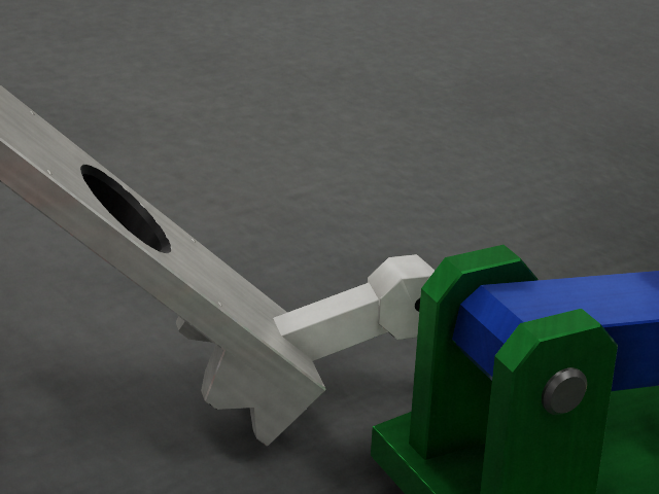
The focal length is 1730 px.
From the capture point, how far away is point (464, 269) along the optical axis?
34.2 centimetres

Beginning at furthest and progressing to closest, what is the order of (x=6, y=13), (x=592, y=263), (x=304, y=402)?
(x=6, y=13) → (x=592, y=263) → (x=304, y=402)

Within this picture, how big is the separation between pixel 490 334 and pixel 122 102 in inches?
9.35

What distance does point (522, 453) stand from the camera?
332 mm

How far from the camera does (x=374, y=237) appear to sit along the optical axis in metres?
0.473

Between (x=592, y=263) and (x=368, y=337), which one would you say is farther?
(x=592, y=263)

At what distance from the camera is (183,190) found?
19.38 inches

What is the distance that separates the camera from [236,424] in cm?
39.3

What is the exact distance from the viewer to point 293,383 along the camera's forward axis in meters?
0.371

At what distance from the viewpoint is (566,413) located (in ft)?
1.090

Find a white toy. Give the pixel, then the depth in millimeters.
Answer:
[95,213], 339 millimeters

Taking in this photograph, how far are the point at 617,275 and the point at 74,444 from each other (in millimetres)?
125

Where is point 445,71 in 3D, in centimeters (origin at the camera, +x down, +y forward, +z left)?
(-5.9, 57.6, -3.9)

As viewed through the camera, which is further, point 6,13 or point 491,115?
point 6,13

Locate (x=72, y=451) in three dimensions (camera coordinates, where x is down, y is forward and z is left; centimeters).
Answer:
(4.5, 38.1, 5.7)

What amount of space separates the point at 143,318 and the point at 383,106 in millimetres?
148

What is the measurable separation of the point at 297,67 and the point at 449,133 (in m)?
0.067

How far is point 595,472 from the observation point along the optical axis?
344 millimetres
